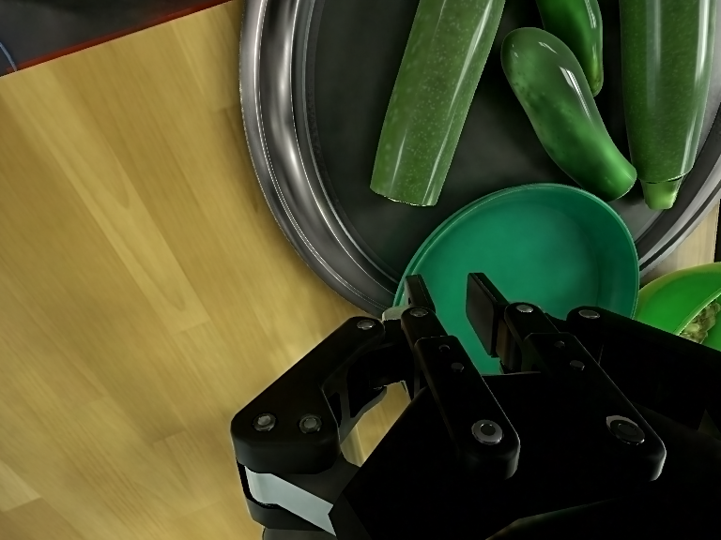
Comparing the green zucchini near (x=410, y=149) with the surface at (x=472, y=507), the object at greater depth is the green zucchini near (x=410, y=149).
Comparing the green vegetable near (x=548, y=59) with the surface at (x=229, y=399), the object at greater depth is the surface at (x=229, y=399).
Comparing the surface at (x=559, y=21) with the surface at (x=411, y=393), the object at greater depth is the surface at (x=559, y=21).
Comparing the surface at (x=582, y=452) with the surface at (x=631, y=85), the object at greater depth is the surface at (x=631, y=85).
